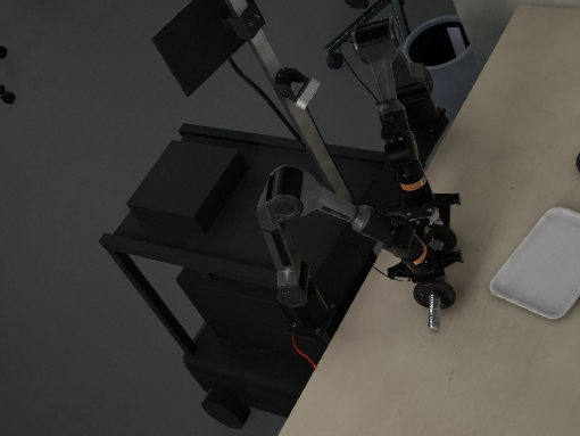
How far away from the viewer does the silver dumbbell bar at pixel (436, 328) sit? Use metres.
2.69

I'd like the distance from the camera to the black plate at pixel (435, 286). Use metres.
2.73

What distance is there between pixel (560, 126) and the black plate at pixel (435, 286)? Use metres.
0.56

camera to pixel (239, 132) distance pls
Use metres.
3.43

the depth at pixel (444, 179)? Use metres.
3.05

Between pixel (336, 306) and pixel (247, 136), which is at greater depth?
pixel (247, 136)

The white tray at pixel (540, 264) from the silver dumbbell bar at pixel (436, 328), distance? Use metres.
0.27

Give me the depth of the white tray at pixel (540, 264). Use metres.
2.76

